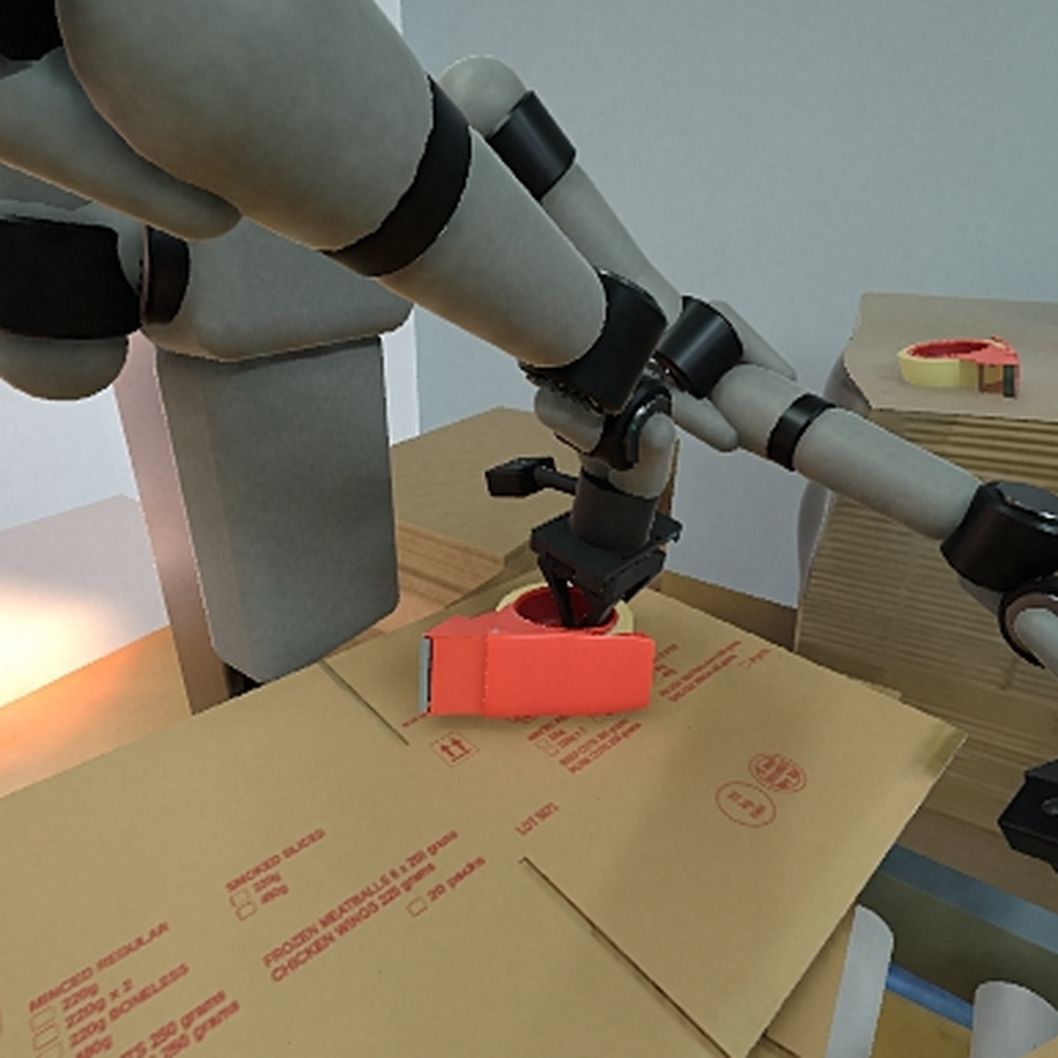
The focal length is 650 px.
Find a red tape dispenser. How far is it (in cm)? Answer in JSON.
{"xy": [494, 661], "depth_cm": 42.1}
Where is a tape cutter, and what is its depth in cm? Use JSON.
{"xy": [933, 360], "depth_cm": 87.1}
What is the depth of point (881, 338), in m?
1.161
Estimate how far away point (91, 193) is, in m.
0.170
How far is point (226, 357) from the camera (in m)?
0.420
